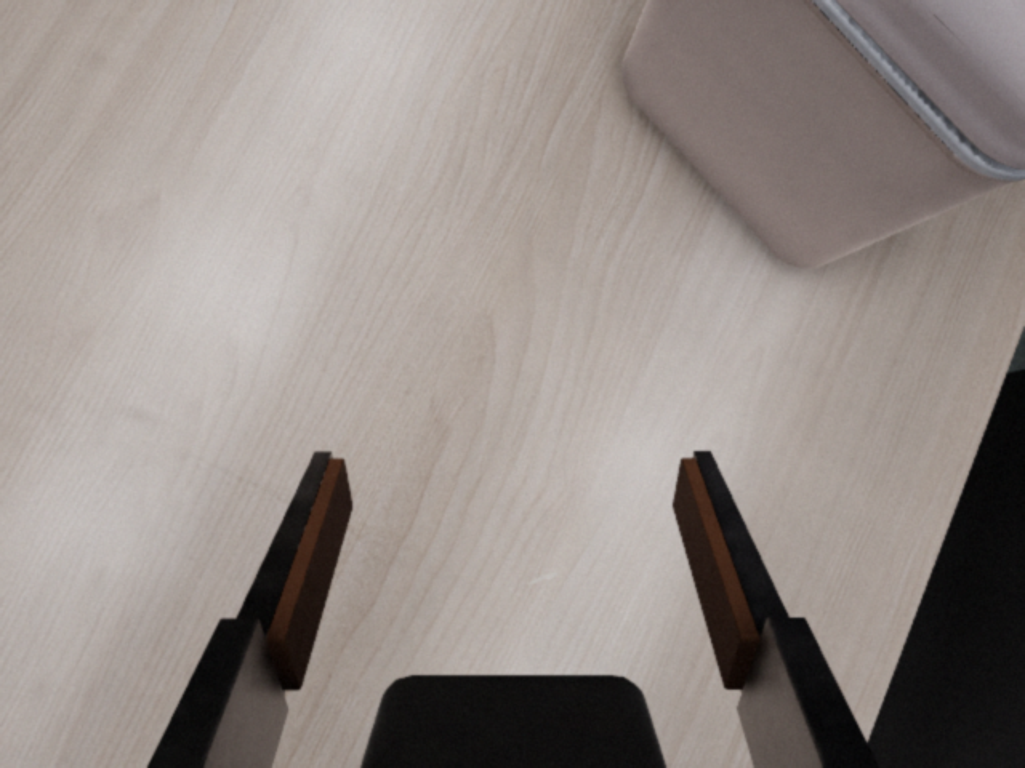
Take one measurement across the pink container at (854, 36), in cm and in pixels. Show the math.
Physical size ≈ 7.6 cm
Edge pixels: (829, 20), (1010, 180)
Size in pixels = √((1010 − 829)² + (180 − 20)²) = 242 px
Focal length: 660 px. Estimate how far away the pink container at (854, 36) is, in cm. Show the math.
Depth = focal length × physical size / size in pixels = 660 × 7.6 / 242 = 20.7 cm
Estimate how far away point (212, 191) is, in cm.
31.0
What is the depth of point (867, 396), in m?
0.33
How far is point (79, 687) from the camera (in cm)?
28.3
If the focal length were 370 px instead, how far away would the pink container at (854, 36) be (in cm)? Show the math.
Depth = focal length × physical size / size in pixels = 370 × 7.6 / 242 = 11.6 cm
